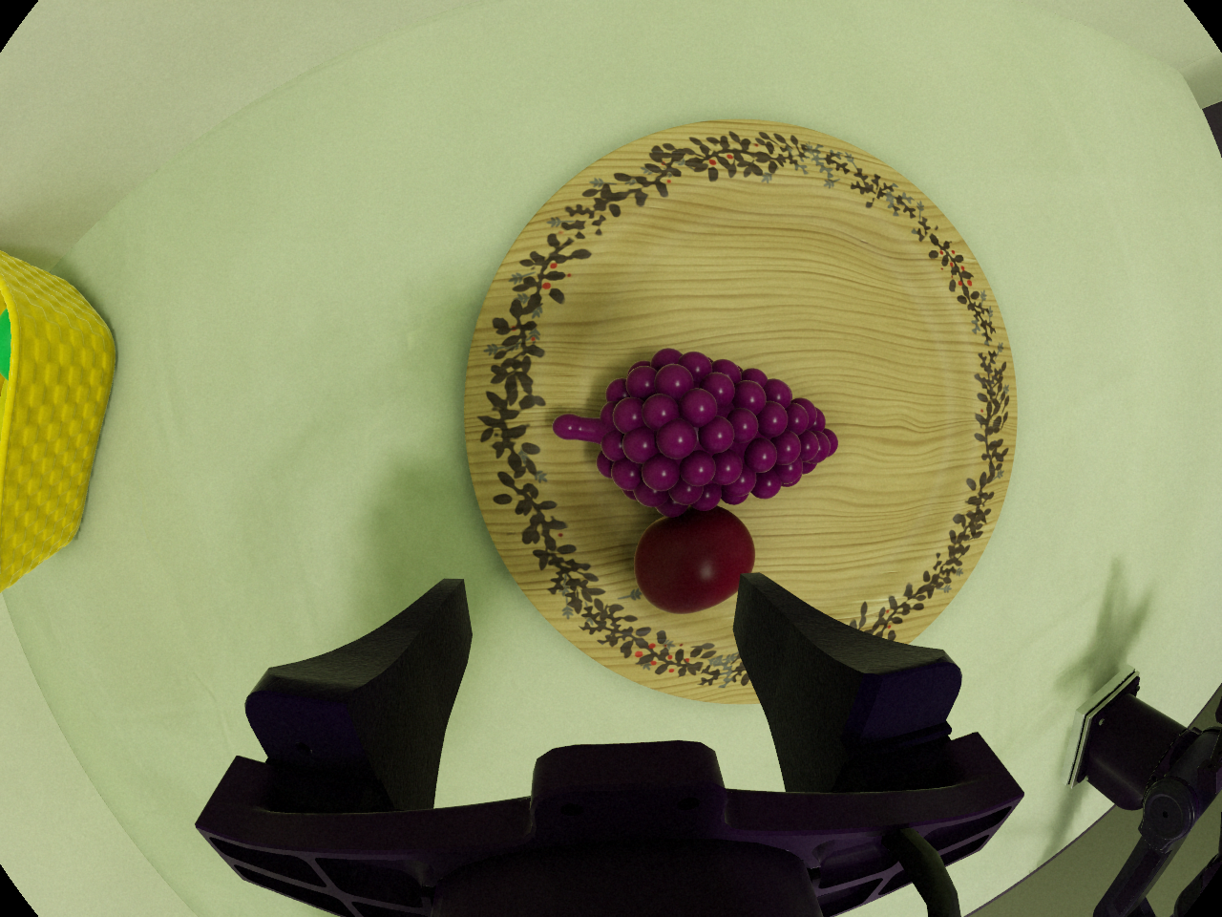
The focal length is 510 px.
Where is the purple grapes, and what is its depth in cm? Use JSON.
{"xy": [723, 447], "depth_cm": 18.2}
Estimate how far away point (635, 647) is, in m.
0.24
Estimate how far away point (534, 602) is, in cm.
23.6
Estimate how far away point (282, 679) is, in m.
0.07
